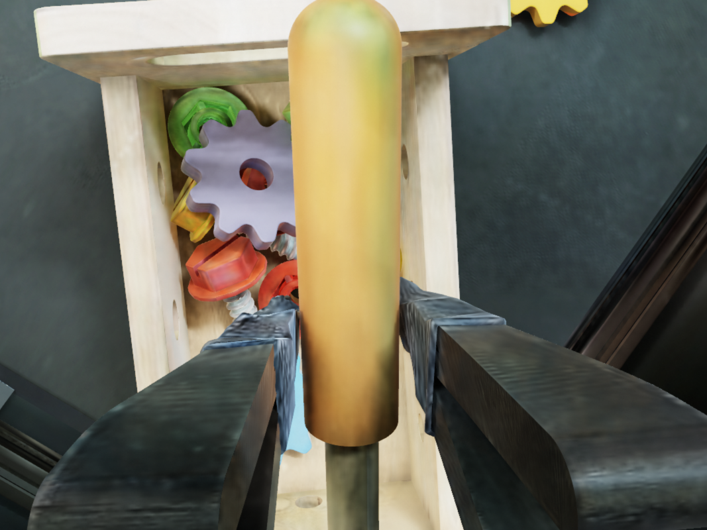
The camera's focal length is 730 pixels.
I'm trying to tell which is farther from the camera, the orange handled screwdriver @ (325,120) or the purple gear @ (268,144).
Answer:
The farther one is the purple gear.
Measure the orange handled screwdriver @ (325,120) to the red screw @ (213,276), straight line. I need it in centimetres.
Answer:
It comes to 17.4 centimetres.
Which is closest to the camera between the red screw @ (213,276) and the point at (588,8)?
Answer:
It looks like the red screw @ (213,276) is nearer.
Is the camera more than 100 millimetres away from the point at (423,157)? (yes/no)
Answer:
yes
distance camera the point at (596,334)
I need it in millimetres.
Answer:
That's 332 millimetres.
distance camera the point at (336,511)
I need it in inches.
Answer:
That's 6.1 inches.
